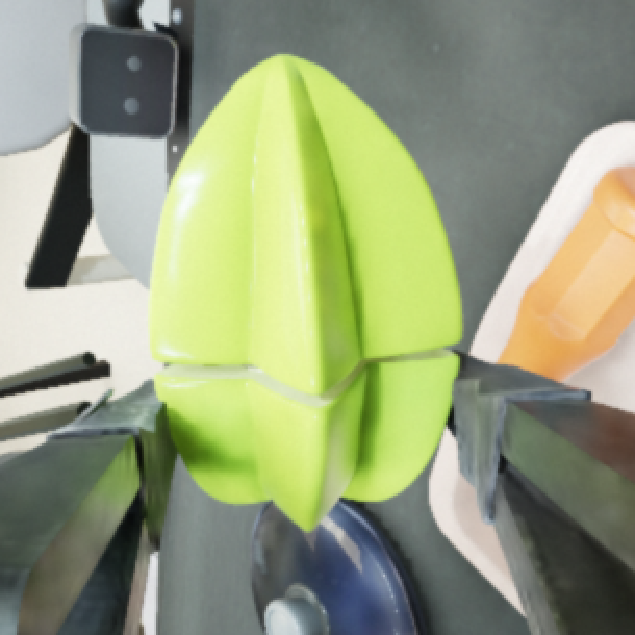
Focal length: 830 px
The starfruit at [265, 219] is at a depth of 4.8 inches.
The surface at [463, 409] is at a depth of 5.5 inches.
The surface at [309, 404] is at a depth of 4.8 inches.
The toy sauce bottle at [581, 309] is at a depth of 8.7 inches.
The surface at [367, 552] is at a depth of 12.8 inches.
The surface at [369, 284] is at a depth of 5.1 inches.
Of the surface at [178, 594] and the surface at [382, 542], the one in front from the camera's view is the surface at [382, 542].
